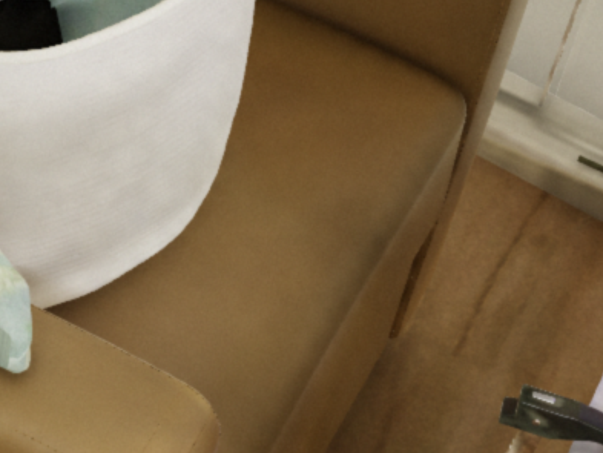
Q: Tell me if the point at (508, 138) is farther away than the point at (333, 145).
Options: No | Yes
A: Yes
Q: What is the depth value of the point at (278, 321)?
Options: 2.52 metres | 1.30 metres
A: 2.52 metres
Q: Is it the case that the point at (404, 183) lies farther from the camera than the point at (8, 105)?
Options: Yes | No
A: Yes
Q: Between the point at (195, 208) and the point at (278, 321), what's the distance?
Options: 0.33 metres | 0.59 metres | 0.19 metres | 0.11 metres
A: 0.11 metres
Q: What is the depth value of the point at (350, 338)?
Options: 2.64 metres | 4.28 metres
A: 2.64 metres
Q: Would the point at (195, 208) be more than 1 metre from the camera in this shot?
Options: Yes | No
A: Yes
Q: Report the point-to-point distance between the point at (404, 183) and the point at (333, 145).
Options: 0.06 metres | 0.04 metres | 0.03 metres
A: 0.06 metres
